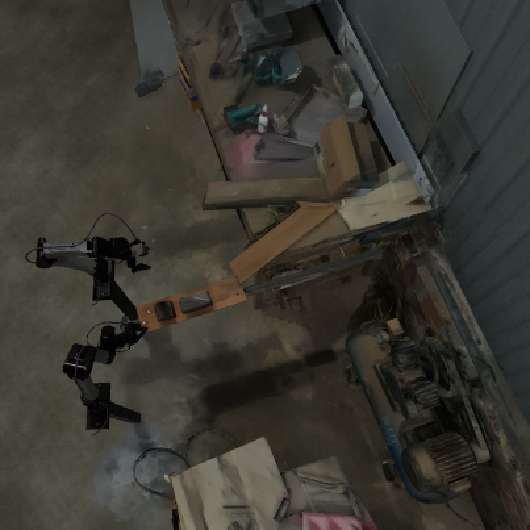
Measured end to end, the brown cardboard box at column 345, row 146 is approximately 37 centimeters.
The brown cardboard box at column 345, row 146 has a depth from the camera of 215 centimeters.
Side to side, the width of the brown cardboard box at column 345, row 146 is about 26 centimeters.
